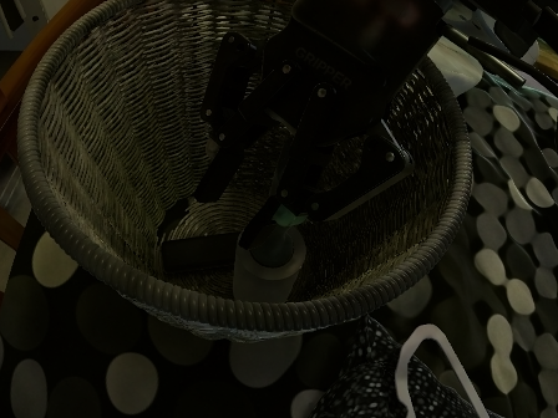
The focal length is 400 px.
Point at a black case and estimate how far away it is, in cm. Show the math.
Position in the image: (174, 261)
Opposite edges: (199, 236), (204, 268)
Span in pixels = sqrt((204 - 199)**2 + (268 - 236)**2) = 32 px
Actual span ~ 3.6 cm
Distance from the camera = focal length * actual span / span in pixels = 400 * 3.6 / 32 = 45.0 cm
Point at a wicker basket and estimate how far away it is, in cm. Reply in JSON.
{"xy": [116, 240], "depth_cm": 30.7}
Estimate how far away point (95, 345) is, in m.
0.385
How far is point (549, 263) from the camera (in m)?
0.514
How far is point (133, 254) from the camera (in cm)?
35.0
